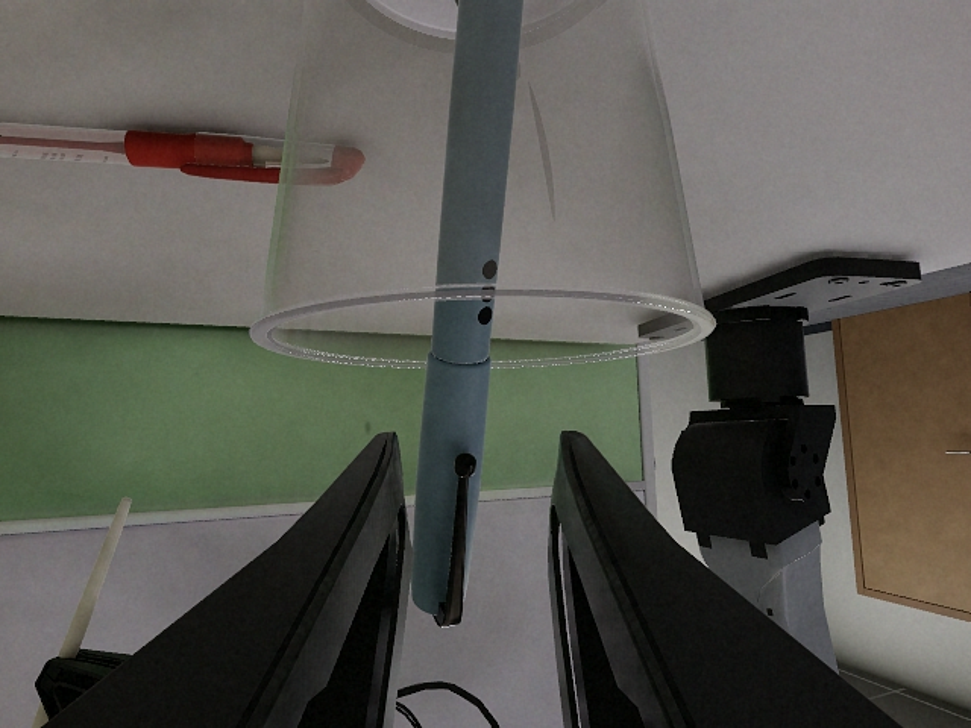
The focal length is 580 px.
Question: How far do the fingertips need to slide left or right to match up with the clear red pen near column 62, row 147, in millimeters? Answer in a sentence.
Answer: The horizontal offset in the image from the tool tip to the clear red pen near column 62, row 147 is 117 mm to the left.

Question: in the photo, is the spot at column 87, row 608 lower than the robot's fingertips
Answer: Yes.

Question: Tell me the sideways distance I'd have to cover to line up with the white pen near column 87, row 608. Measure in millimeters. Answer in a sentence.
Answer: The arm's lateral step to align the jaws with the white pen near column 87, row 608 is 180 mm to the left.

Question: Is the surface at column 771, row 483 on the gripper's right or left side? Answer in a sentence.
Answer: Measured against the claw, the surface at column 771, row 483 lies right.

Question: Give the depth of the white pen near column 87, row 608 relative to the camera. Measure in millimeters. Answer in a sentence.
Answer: The estimated depth of the white pen near column 87, row 608 from the camera is 268 mm.

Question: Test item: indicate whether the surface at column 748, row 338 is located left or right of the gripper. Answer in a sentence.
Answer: With the gripper as reference, the surface at column 748, row 338 sits to the right.

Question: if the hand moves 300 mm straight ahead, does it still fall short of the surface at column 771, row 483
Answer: No.

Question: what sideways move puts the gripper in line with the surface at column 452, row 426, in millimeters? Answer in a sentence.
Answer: The left-right offset of the surface at column 452, row 426 with respect to the end effector is 5 mm to the left.

